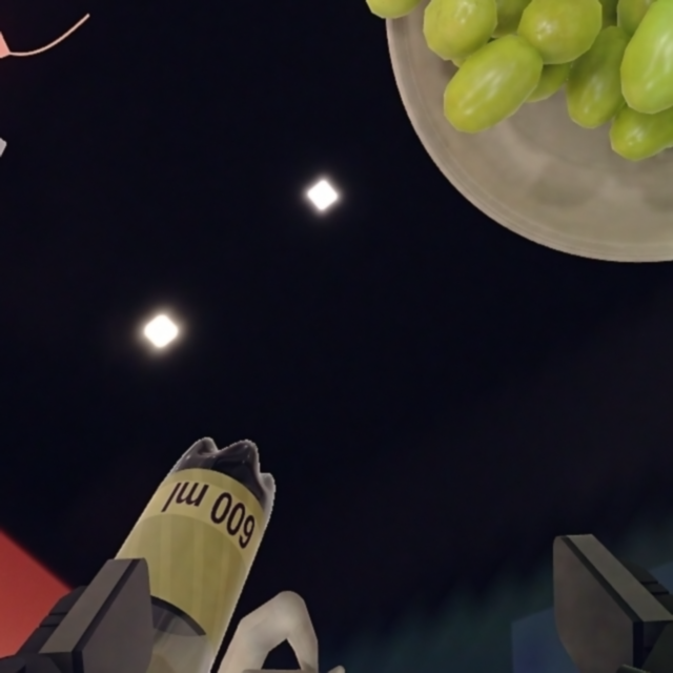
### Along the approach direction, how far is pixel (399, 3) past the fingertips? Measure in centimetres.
9 cm or so.

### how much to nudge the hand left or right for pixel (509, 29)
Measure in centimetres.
Maybe 5 cm to the right.

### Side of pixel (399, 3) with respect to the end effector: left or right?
I'm going with right.

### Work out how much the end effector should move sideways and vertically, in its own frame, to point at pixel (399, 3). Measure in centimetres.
Move 2 cm to the right and 15 cm up.

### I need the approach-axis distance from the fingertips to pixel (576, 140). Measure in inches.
I'd say 6 in.

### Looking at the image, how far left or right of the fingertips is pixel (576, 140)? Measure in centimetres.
Just about 10 cm to the right.

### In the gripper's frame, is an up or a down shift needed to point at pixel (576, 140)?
In the gripper frame, pointing straight at pixel (576, 140) requires the gripper to move up.

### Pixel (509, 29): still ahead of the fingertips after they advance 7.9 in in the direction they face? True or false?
false

